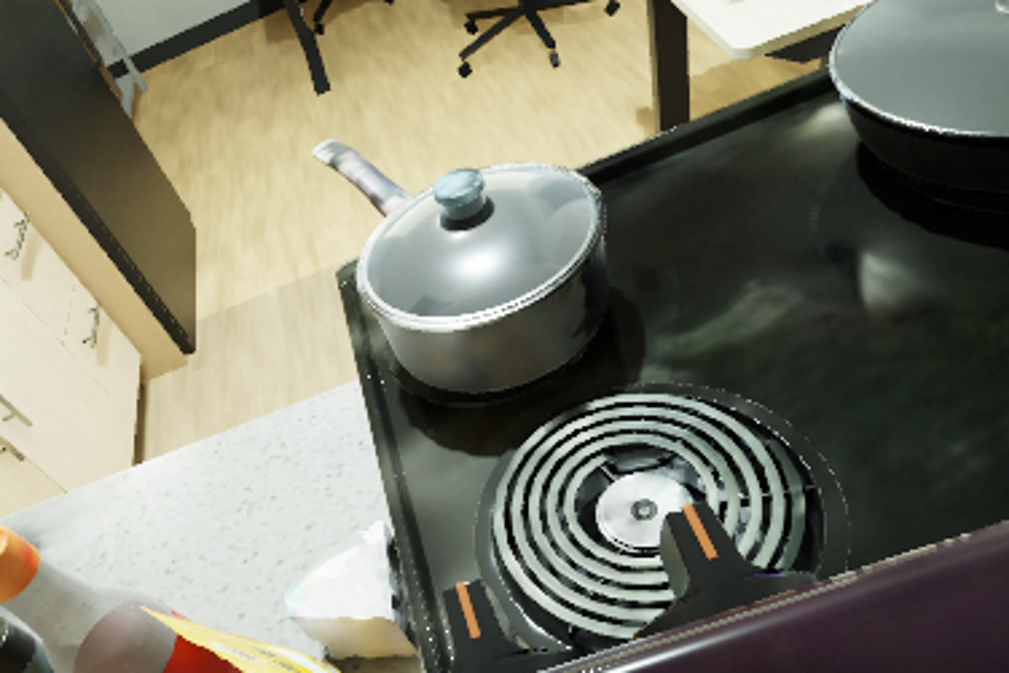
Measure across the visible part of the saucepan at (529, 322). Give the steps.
Real size ≈ 16.6 cm
Opposite edges: (402, 365), (608, 296)
Size in pixels = √((608 − 402)² + (365 − 296)²) = 217 px
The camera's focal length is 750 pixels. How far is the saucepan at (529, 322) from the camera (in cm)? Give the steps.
Distance from the camera = focal length × real size / size in pixels = 750 × 16.6 / 217 = 57.4 cm
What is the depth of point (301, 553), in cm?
62.5
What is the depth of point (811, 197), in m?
0.620
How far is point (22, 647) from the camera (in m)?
0.445
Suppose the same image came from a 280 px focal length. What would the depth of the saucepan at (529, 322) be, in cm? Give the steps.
Distance from the camera = focal length × real size / size in pixels = 280 × 16.6 / 217 = 21.4 cm
